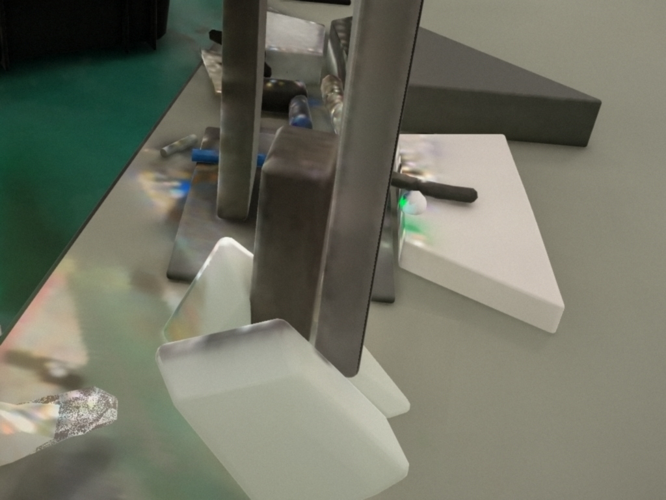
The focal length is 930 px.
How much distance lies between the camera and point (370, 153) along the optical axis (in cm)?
48.4

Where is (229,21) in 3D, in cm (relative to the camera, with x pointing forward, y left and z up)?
(70.6, 7.8, 17.3)

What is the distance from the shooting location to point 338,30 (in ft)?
3.44

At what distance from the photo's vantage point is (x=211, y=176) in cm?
87.0

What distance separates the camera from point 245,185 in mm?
796

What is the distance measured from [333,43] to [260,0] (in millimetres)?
356

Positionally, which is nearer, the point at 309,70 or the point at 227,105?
the point at 227,105

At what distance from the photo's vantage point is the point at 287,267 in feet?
1.99

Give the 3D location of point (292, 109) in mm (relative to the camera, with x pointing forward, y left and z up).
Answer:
(955, 42, 145)

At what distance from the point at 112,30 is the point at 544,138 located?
49.3 cm

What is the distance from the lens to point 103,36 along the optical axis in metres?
1.04

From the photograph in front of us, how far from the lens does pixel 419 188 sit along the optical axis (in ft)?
2.77

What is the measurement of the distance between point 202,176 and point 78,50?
27.9cm

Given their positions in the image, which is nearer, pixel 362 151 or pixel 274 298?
pixel 362 151

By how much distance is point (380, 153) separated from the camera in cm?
48.4

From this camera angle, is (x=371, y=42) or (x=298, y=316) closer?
(x=371, y=42)

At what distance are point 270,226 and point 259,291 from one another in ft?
0.18
